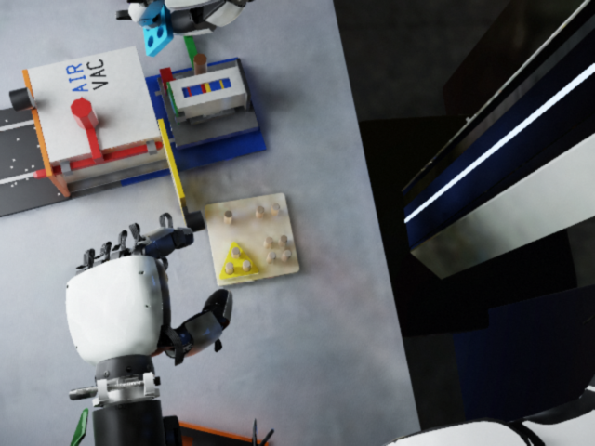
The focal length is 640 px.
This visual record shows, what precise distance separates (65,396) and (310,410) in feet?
0.97

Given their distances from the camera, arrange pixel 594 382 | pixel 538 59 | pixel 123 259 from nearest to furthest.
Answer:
1. pixel 594 382
2. pixel 123 259
3. pixel 538 59

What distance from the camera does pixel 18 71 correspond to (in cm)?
85.4

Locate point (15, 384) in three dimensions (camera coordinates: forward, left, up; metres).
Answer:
(0.765, 0.337, -0.193)

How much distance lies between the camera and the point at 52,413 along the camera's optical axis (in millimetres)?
762

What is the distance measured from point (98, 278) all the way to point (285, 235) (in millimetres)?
317

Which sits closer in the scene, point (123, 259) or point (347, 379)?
point (123, 259)

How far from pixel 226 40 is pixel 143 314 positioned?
1.613 ft

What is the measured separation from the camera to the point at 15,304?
0.79m

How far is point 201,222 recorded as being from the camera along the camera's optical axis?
0.73m

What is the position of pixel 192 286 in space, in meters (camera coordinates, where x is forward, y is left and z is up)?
(0.816, 0.133, -0.081)

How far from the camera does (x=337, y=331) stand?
82.6 centimetres

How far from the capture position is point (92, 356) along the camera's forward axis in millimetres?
545

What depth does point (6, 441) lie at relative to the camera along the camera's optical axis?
749mm

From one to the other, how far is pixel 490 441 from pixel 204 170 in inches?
22.25

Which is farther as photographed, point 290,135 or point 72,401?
point 290,135

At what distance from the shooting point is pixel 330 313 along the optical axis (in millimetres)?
830
